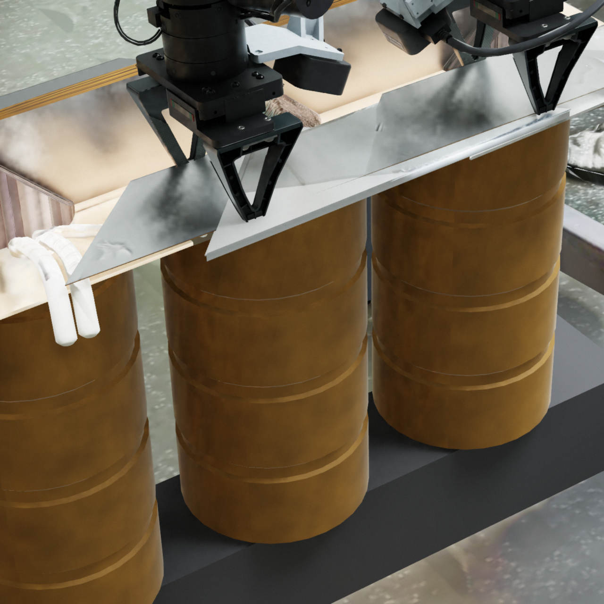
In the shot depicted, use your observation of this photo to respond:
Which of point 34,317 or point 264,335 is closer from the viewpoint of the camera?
point 34,317

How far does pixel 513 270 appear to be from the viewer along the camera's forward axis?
1.545 meters

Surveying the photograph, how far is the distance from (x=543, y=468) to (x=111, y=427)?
0.559m

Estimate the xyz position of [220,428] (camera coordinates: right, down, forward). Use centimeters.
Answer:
(-7.0, 10.8, 149.6)

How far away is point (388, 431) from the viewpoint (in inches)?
66.55

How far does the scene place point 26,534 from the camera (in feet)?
4.556

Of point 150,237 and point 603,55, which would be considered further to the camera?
point 603,55

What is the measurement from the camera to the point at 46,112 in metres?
1.263

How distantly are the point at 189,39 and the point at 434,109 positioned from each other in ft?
0.802

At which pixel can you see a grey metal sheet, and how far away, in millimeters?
(417, 104), 1338 millimeters

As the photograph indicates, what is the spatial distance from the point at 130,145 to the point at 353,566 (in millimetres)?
536

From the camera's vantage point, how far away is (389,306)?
1.608 metres

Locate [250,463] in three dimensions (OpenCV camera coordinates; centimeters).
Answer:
(-4.4, 13.9, 150.8)

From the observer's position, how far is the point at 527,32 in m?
1.258

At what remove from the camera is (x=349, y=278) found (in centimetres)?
144.8

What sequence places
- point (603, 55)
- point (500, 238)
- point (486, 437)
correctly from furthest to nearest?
point (486, 437) > point (500, 238) > point (603, 55)

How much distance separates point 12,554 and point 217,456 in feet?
0.682

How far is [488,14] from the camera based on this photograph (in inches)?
50.44
